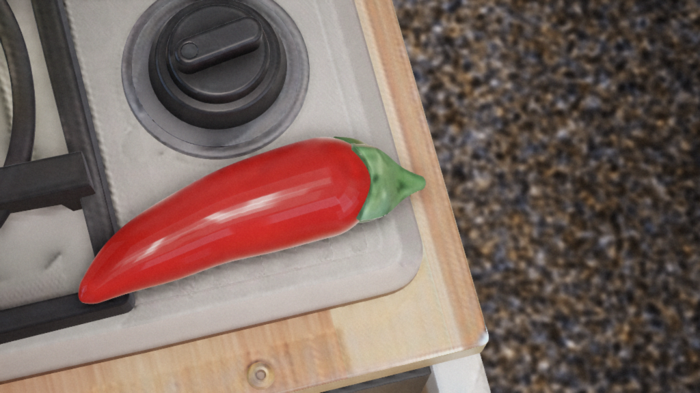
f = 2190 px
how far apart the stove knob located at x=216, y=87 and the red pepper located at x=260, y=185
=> The stove knob located at x=216, y=87 and the red pepper located at x=260, y=185 are 33 millimeters apart.
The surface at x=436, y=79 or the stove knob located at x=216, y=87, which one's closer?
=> Of the two, the stove knob located at x=216, y=87 and the surface at x=436, y=79, the one nearest the camera is the stove knob located at x=216, y=87.
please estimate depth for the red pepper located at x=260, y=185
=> Measured from the camera, the red pepper located at x=260, y=185 is 549 millimeters away.
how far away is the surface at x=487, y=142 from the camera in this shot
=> The range from the camera to the surface at x=487, y=142 is 1157 millimeters.
